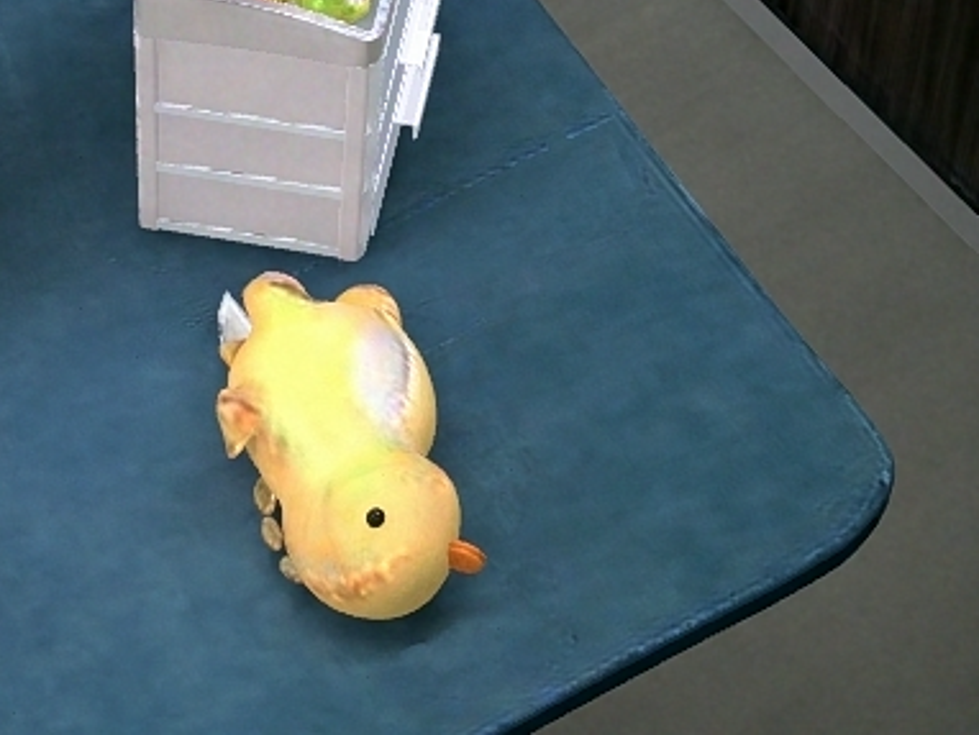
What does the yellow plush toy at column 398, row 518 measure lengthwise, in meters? ~0.21 m
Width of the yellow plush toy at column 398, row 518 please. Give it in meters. ~0.11 m
